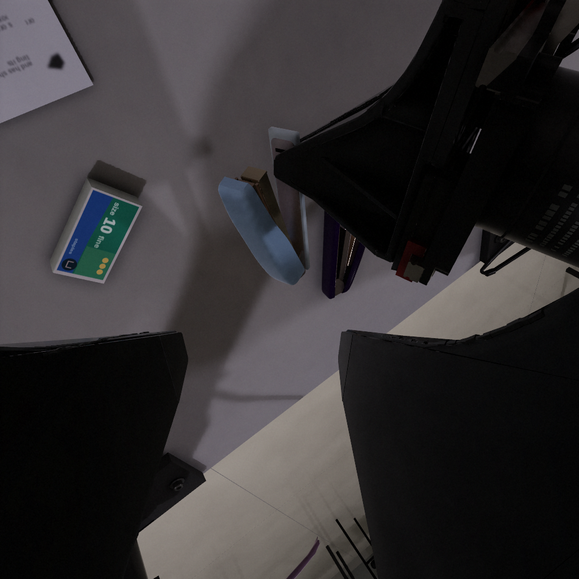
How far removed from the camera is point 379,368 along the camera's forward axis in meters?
0.070

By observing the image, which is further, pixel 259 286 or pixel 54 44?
pixel 259 286

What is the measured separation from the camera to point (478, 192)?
124 mm

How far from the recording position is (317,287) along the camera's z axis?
36.2 cm

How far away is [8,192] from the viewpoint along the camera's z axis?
0.636 feet

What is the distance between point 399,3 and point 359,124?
0.154 m

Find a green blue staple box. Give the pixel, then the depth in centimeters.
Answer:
(112, 215), 21.3 centimeters

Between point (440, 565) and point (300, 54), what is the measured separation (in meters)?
0.251

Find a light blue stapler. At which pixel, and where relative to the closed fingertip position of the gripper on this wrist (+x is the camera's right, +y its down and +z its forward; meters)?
[272, 242], offset (-0.001, -0.034, 0.096)

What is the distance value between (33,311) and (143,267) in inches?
2.60

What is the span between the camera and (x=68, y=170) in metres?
0.202

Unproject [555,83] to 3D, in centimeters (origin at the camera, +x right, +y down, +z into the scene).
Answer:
(8.0, -6.2, 12.0)

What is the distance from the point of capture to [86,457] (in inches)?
2.41

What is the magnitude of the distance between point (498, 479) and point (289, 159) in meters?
0.182

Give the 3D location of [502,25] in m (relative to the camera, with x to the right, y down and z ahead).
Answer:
(0.058, -0.071, 0.108)

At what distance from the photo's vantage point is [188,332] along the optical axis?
308 millimetres

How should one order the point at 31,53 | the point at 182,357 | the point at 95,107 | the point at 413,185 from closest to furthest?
the point at 182,357
the point at 413,185
the point at 31,53
the point at 95,107

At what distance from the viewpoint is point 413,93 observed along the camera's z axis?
13.6cm

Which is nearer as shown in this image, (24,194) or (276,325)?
(24,194)
